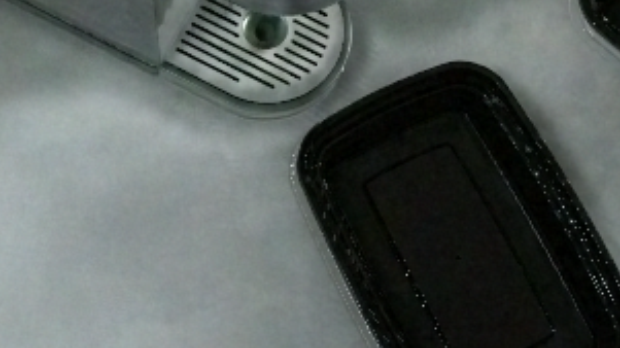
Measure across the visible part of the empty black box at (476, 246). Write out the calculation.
True size ≈ 15.0 cm
Opposite edges: (358, 306), (578, 196)
Size in pixels = √((578 − 358)² + (306 − 196)²) = 246 px
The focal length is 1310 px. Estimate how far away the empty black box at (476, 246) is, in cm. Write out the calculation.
Distance from the camera = focal length × true size ÷ size in pixels = 1310 × 15.0 ÷ 246 = 79.9 cm
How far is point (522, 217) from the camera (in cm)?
81.9
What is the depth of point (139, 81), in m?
0.851
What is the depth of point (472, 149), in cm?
83.3
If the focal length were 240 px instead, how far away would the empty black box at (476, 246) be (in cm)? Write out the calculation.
Distance from the camera = focal length × true size ÷ size in pixels = 240 × 15.0 ÷ 246 = 14.6 cm
